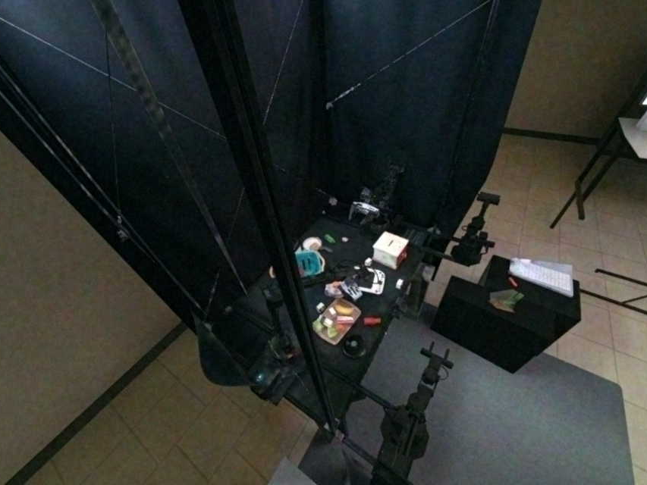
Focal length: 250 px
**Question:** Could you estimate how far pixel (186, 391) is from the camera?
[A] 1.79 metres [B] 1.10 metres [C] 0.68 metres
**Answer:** A

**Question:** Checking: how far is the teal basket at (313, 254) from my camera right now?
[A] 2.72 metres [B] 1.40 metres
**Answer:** B

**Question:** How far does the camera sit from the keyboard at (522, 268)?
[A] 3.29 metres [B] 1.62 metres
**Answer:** B

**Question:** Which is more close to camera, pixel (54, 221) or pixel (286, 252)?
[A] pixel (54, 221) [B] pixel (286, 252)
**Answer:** B

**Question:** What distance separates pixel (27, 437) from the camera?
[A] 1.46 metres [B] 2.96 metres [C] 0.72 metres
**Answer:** A

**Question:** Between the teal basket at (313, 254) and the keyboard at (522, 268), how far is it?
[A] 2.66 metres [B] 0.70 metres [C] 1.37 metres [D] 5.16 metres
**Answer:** C

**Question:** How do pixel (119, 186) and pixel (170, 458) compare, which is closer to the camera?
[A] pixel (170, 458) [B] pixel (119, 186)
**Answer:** B

